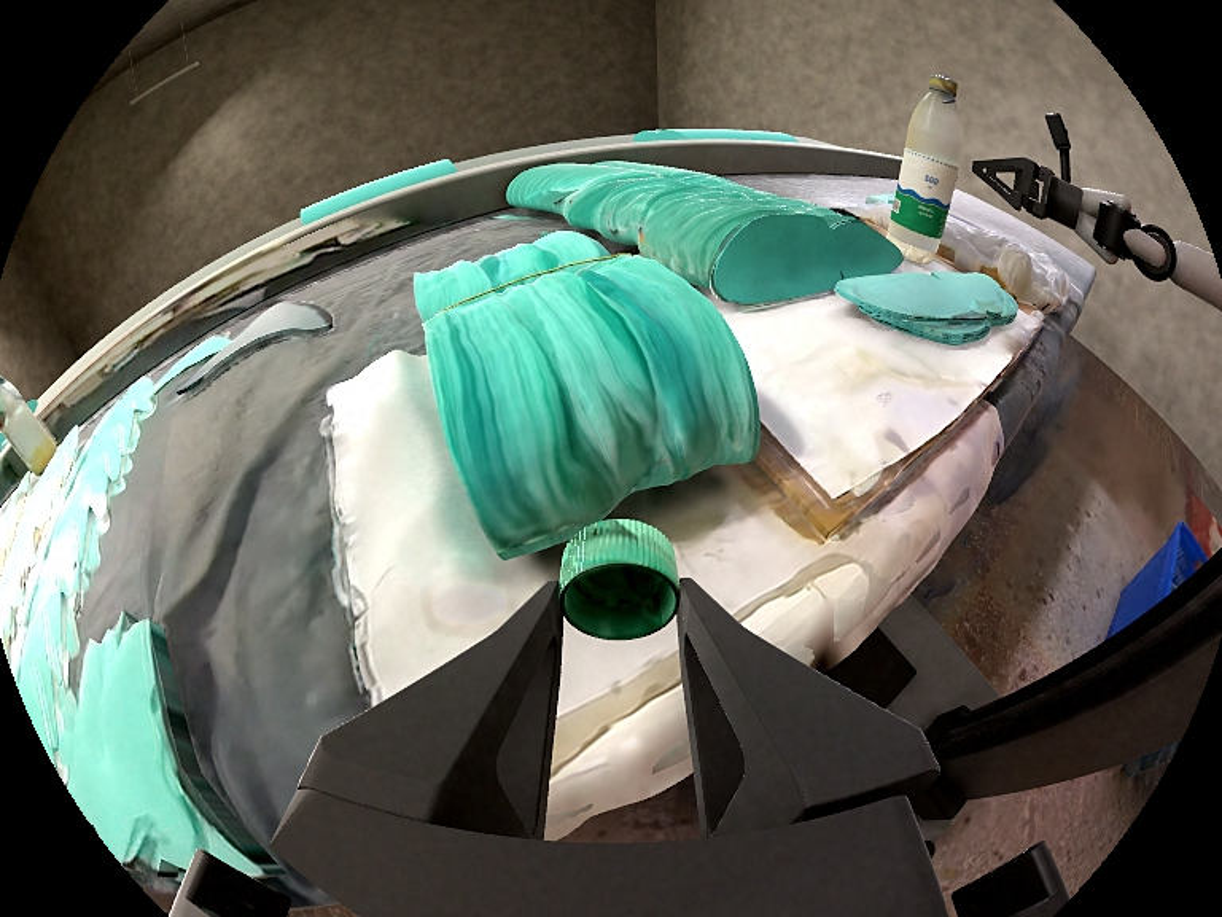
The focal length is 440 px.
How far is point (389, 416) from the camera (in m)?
0.22
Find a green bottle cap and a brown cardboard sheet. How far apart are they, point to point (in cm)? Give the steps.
Green bottle cap: at (608, 556), depth ≈ 10.0 cm
Brown cardboard sheet: at (809, 505), depth ≈ 17.7 cm
Gap across the image ≈ 8.7 cm
Depth gap = 17.7 − 10.0 = 7.7 cm
Distance = √(gap across the image² + depth gap²) = √(8.7² + 7.7²) = 11.6 cm
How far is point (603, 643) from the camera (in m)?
0.15
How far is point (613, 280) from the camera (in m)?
0.20
